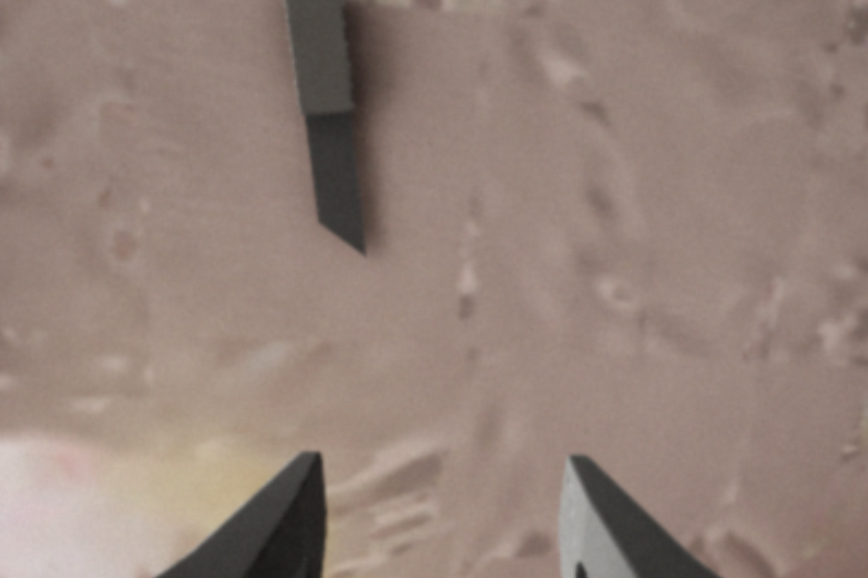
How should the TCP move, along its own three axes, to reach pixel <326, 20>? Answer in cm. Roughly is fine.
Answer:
left by 3 cm, up by 4 cm, forward by 12 cm
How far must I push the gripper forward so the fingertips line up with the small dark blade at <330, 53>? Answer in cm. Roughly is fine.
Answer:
~12 cm
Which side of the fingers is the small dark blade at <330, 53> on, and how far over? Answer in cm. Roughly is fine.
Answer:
left by 3 cm
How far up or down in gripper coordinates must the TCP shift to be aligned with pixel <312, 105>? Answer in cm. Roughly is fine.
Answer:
up by 2 cm
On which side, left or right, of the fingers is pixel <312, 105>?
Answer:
left
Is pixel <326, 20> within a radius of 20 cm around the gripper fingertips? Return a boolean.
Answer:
true
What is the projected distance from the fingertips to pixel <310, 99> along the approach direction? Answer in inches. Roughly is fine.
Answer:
~5 in
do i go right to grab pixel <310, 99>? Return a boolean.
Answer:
false
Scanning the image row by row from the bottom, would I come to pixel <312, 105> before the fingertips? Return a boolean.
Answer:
false
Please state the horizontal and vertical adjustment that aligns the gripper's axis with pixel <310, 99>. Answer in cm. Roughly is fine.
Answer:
left by 4 cm, up by 2 cm
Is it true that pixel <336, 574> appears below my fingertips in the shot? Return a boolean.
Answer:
true
